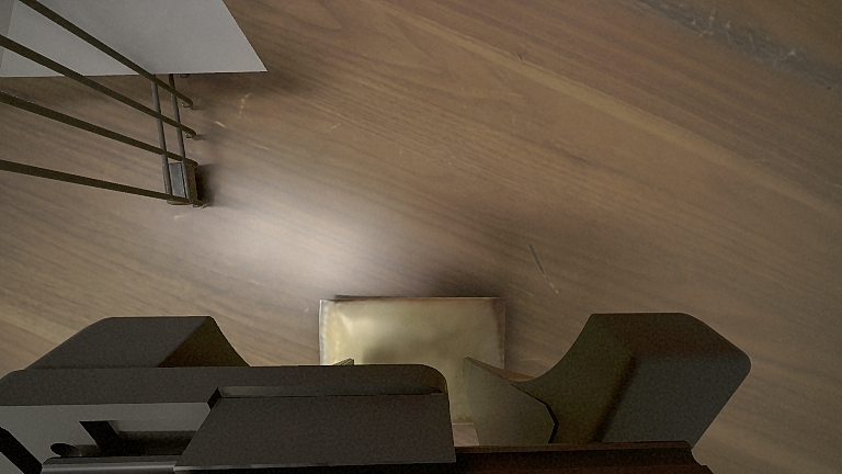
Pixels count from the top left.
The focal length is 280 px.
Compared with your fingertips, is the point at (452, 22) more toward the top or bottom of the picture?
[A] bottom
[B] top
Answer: B
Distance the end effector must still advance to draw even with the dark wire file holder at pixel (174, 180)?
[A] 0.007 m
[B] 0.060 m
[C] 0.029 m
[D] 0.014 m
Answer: B
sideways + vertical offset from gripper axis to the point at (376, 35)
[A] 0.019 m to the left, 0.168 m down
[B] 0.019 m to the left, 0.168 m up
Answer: B
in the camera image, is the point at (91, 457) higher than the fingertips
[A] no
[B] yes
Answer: A
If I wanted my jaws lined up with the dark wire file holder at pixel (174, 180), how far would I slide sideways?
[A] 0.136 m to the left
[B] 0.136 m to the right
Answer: A
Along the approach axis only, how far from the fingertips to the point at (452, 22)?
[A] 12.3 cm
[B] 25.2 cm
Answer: A
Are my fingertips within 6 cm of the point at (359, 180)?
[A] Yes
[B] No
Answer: B
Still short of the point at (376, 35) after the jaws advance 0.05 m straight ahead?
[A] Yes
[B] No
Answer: A
